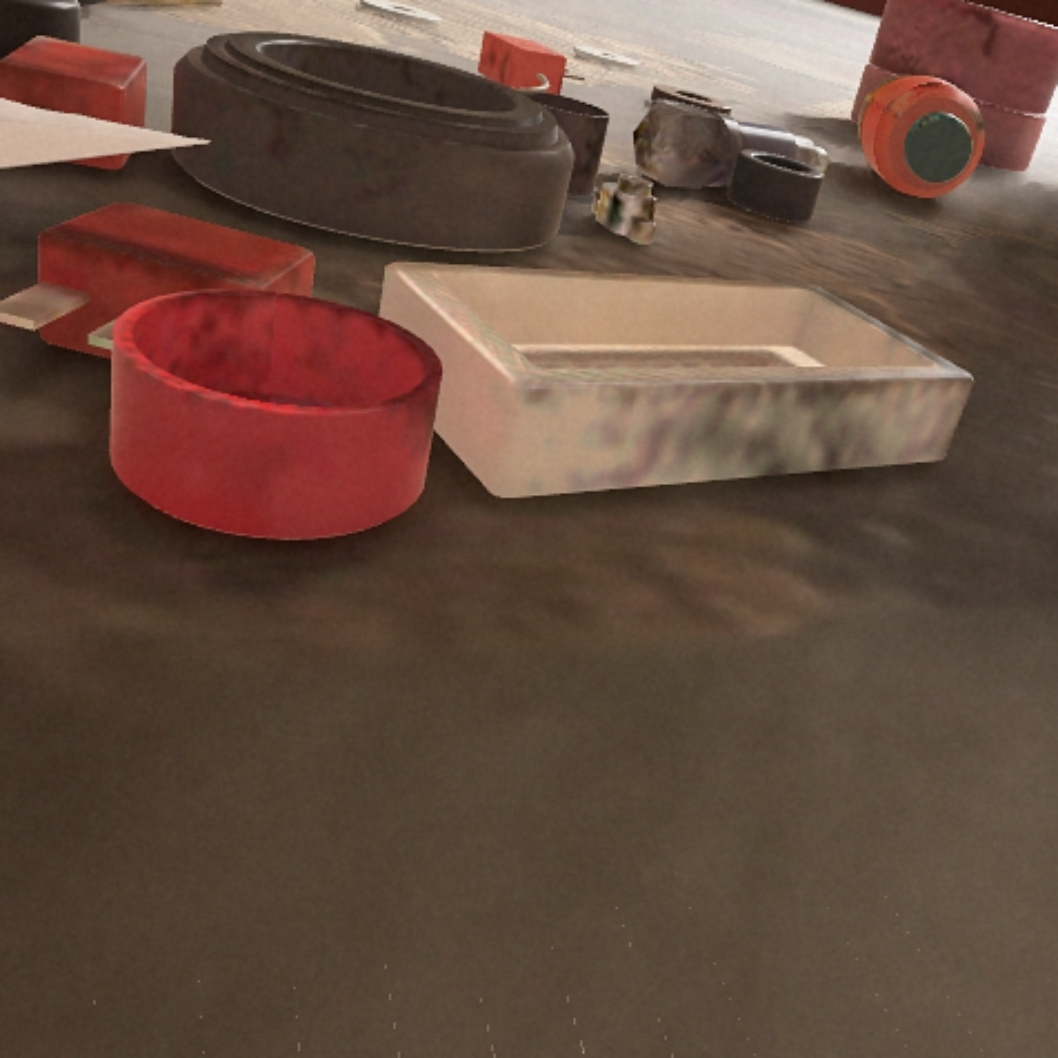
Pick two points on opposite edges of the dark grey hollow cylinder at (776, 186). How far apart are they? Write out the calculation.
Actual span ≈ 1.8 cm
Edge pixels: (731, 174), (817, 198)
Span in the image = √((817 − 731)² + (198 − 174)²) = 89 px
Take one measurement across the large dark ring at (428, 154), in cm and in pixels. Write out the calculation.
Actual span ≈ 5.2 cm
Edge pixels: (173, 103), (568, 182)
Span in the image = √((568 − 173)² + (182 − 103)²) = 403 px
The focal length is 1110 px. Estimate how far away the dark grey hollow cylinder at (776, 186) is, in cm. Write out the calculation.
Depth = focal length × actual span ÷ span in the image = 1110 × 1.8 ÷ 89 = 22.4 cm
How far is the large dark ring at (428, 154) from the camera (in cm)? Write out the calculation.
Depth = focal length × actual span ÷ span in the image = 1110 × 5.2 ÷ 403 = 14.3 cm
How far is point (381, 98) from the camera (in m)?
0.142
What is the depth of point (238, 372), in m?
0.092
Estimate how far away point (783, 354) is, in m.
0.135
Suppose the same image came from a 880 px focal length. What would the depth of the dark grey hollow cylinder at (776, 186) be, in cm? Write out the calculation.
Depth = focal length × actual span ÷ span in the image = 880 × 1.8 ÷ 89 = 17.8 cm
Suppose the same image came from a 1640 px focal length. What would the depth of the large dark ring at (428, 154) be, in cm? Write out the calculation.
Depth = focal length × actual span ÷ span in the image = 1640 × 5.2 ÷ 403 = 21.2 cm
